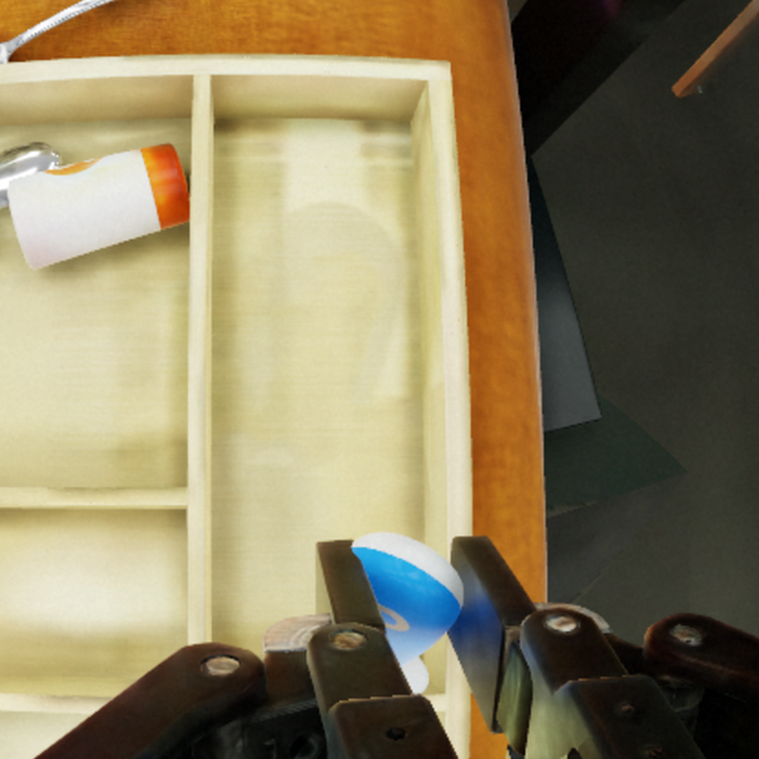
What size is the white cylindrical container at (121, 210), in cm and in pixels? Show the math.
Physical span ≈ 5.9 cm
Edge pixels: (14, 227), (183, 174)
Span in the image = √((183 - 14)² + (227 - 174)²) = 177 px
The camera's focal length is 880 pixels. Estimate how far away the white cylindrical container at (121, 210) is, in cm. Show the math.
Depth = focal length · physical span / span in the image = 880 · 5.9 / 177 = 29.3 cm
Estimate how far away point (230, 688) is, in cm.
11.1
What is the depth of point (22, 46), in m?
0.43
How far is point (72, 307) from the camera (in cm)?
30.6
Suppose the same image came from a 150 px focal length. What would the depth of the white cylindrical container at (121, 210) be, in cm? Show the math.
Depth = focal length · physical span / span in the image = 150 · 5.9 / 177 = 5.0 cm
